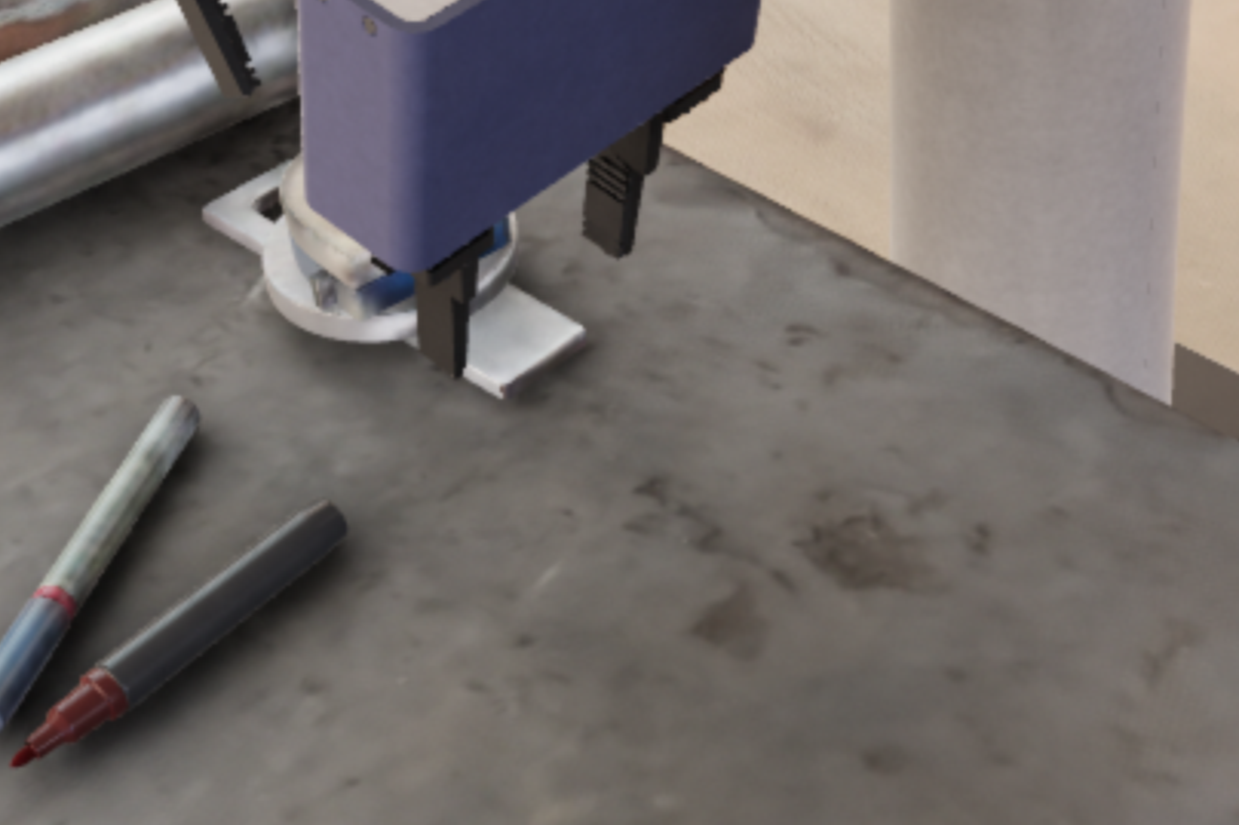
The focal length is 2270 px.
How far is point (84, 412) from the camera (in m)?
0.75
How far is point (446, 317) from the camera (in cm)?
66.7
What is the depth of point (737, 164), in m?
2.46
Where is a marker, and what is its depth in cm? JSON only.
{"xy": [84, 559], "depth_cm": 67.3}
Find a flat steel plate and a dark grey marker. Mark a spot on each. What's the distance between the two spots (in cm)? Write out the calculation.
Flat steel plate: pixel (504, 338), depth ~ 74.9 cm
Dark grey marker: pixel (314, 529), depth ~ 67.3 cm
Difference across the image ~ 7.6 cm
Depth difference = 74.9 - 67.3 = 7.6 cm
Distance = sqrt(difference across the image**2 + depth difference**2) = sqrt(7.6**2 + 7.6**2) = 10.7 cm
